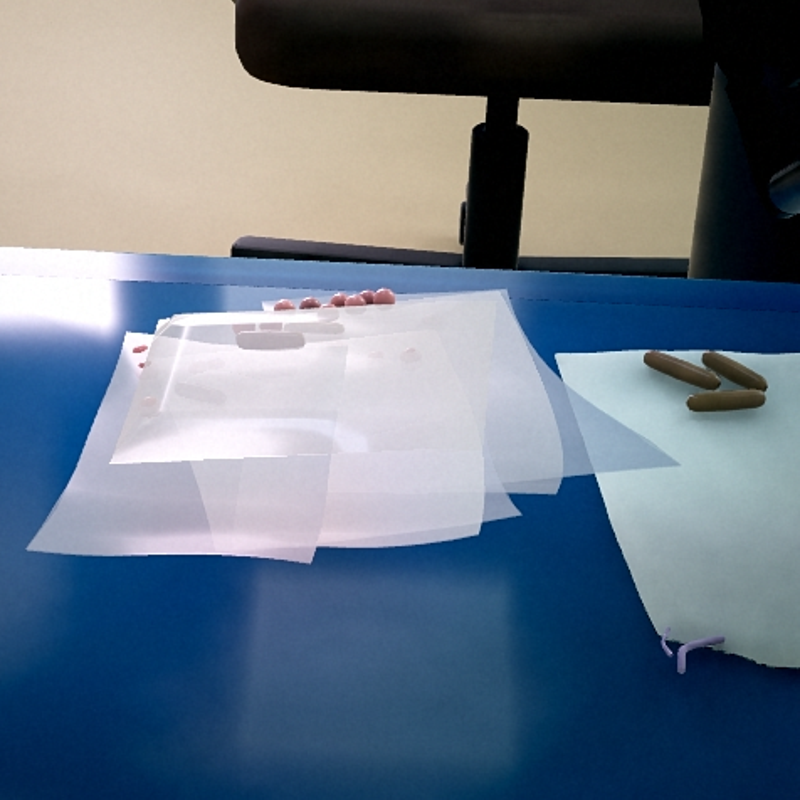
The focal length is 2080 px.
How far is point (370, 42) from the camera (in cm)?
166.4
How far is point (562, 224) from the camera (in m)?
2.378
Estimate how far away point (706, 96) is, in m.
1.668
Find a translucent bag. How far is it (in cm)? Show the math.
Location: (205, 390)
Edges: (136, 387), (490, 375)
Size in the image = sqrt((490 - 136)**2 + (387 - 375)**2) = 354 px
Physical size ~ 9.0 cm
Depth = focal length * physical size / size in the image = 2080 * 9.0 / 354 = 52.9 cm
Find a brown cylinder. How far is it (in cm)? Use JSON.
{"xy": [711, 358], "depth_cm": 57.0}
